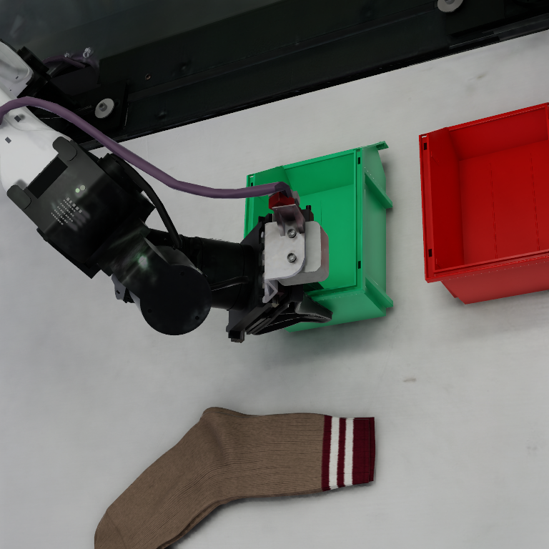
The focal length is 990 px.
Is the spot at (x=120, y=46) nearer the camera than the spot at (x=475, y=523), or is it the reverse?
[A] the spot at (x=120, y=46)
[B] the spot at (x=475, y=523)
B
Distance from camera: which is greater, the brown socks at pixel (x=322, y=457) or the spot at (x=127, y=130)?
[A] the spot at (x=127, y=130)
[B] the brown socks at pixel (x=322, y=457)
A
how much further back is the spot at (x=181, y=203) compared to the spot at (x=470, y=379)
[A] 36.4 cm
[B] 25.0 cm
B
Need depth of the spot at (x=510, y=154) from the camera.
[A] 56.5 cm
[B] 92.1 cm
B
What's the depth to the spot at (x=236, y=179)?
[A] 73.6 cm
[B] 50.3 cm
[C] 107.6 cm
[D] 157.3 cm
C
